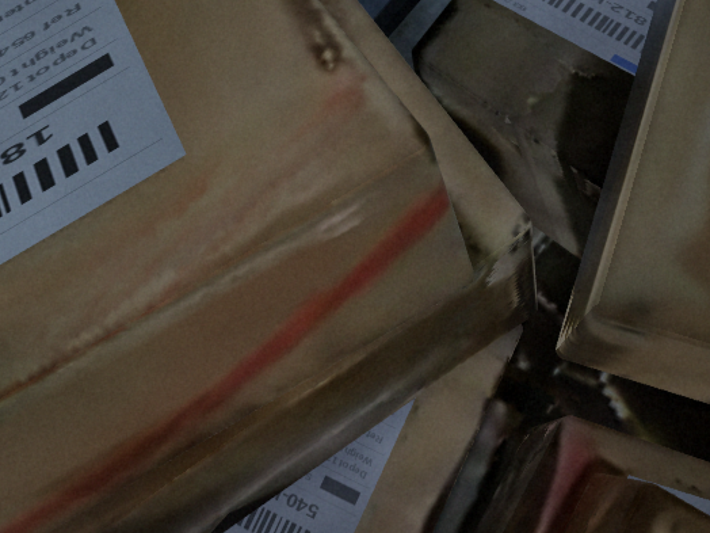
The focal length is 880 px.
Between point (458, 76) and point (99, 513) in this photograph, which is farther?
point (458, 76)

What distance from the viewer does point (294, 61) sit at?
6.06 inches

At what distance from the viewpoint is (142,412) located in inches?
7.51

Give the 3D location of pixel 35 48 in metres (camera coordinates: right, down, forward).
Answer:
(-0.059, -0.040, 0.165)

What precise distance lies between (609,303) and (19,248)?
11.2 centimetres

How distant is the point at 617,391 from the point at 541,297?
0.196ft

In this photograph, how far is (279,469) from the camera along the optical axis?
296 millimetres

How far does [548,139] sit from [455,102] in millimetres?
48

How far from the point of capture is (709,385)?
221 millimetres

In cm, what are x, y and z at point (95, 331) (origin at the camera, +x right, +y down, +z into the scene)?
(-4.3, 1.1, 14.8)

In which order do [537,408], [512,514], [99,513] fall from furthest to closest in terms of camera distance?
[537,408], [512,514], [99,513]

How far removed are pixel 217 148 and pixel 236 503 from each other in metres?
0.180

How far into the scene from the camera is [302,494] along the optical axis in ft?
1.077

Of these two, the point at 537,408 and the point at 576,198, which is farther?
the point at 537,408

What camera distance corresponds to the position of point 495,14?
1.175 feet

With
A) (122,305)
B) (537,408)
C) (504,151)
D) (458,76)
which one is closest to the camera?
(122,305)

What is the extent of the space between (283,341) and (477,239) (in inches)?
2.60

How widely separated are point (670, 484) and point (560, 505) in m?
0.033

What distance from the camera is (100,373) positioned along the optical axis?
16.1 cm

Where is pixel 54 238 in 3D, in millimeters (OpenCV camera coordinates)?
(-52, -5, 155)

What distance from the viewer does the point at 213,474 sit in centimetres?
25.2

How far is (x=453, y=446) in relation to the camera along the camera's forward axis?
326 millimetres

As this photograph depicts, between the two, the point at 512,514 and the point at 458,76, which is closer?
the point at 512,514
